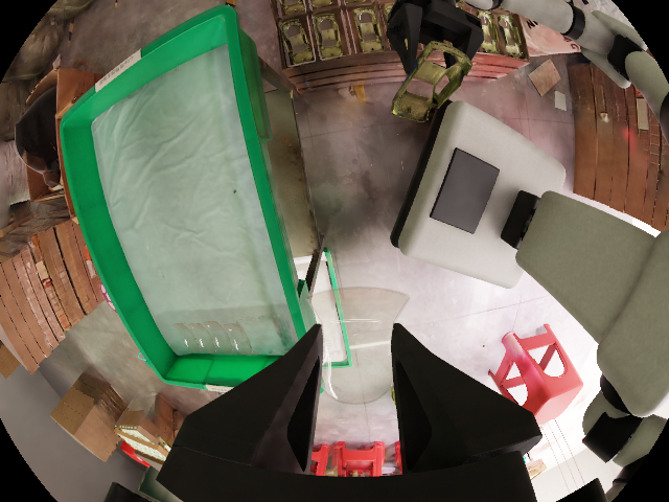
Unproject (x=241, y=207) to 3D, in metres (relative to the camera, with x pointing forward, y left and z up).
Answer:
(0.342, 0.130, 0.061)

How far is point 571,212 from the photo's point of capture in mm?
300

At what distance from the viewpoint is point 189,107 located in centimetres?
28.4

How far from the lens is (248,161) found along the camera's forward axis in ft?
1.034

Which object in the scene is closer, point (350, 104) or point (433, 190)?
point (433, 190)

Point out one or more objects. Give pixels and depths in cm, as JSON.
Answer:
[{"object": "green toy car shell", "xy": [429, 70], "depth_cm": 22.8}, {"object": "green tray", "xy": [82, 165], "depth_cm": 27.5}, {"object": "red stool", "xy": [560, 392], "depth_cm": 66.0}]

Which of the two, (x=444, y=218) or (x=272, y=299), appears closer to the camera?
(x=272, y=299)

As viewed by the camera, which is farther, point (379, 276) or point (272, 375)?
point (379, 276)

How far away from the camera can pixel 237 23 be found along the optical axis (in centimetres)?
18.3

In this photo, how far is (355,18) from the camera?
42.9 centimetres

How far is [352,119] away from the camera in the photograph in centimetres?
73.8

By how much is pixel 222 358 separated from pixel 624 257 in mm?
711

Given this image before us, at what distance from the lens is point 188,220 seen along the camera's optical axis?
1.157 feet

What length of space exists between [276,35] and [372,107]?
415mm

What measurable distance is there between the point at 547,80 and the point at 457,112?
58.5cm

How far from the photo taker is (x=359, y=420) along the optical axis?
4.488 feet

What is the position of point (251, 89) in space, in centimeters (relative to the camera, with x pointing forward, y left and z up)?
(24.5, 9.5, 18.5)

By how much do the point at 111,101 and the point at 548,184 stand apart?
1066mm
